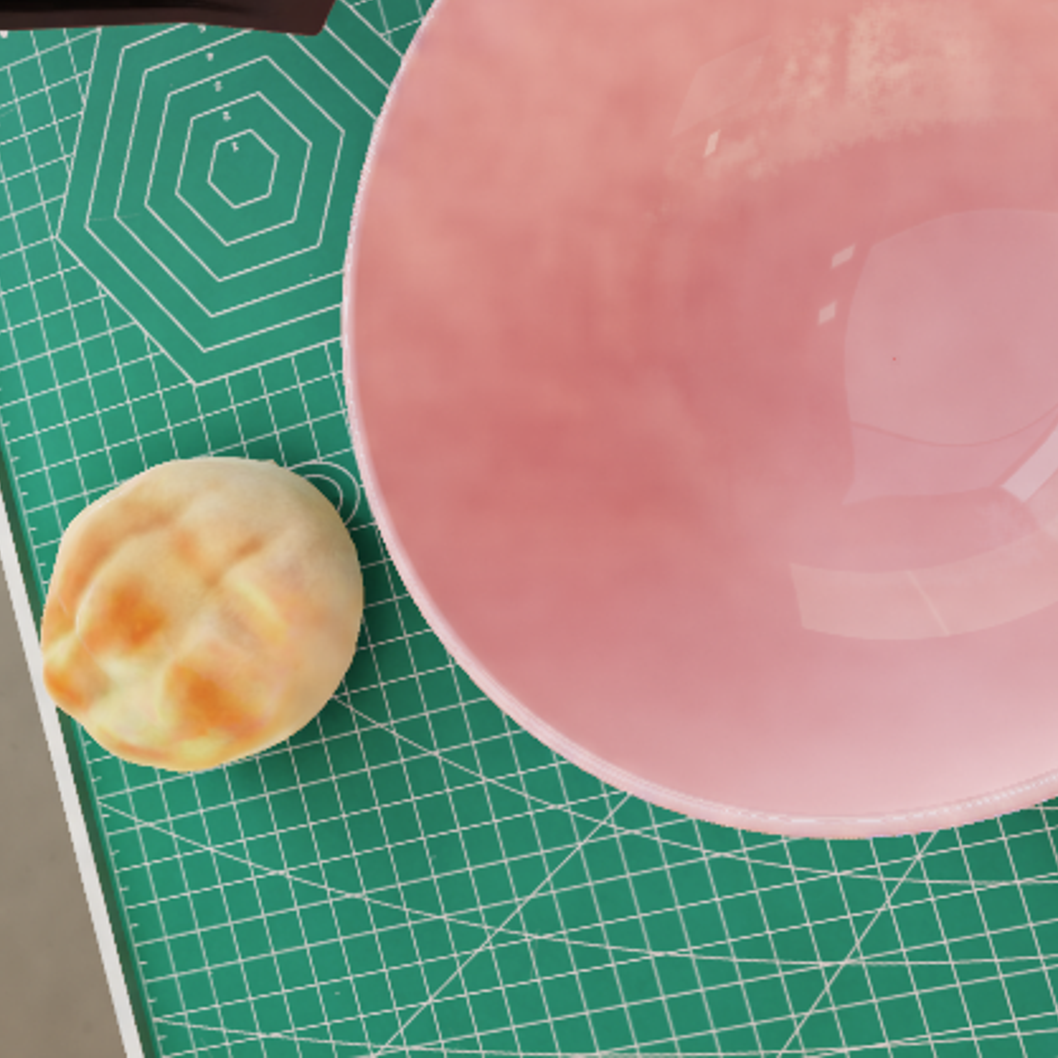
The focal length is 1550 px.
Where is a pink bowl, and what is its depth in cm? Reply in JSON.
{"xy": [744, 300], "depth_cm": 36.1}
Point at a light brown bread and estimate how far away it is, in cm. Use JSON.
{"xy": [219, 582], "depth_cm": 36.2}
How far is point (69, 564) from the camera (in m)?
0.37
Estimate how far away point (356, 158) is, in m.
0.40
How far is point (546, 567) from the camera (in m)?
0.32
